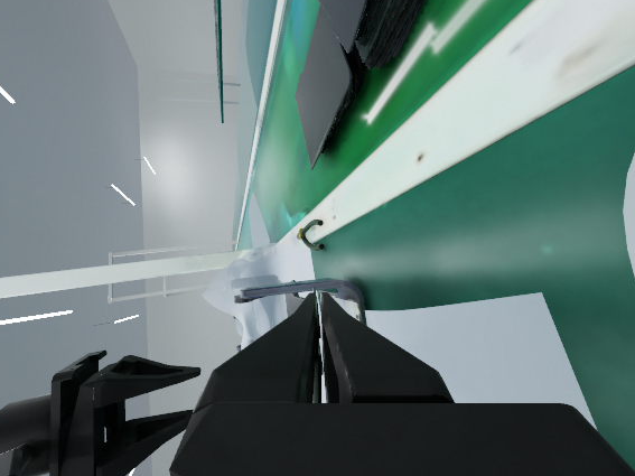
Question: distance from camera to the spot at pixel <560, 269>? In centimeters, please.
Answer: 12.7 centimeters

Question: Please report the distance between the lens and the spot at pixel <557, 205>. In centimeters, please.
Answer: 12.4 centimeters

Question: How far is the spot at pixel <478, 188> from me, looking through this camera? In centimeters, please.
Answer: 15.9 centimeters

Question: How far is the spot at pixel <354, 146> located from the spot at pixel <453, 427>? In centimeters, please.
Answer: 30.0 centimeters

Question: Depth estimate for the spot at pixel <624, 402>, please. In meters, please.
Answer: 0.115 meters

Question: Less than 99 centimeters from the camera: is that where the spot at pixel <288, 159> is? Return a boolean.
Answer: True

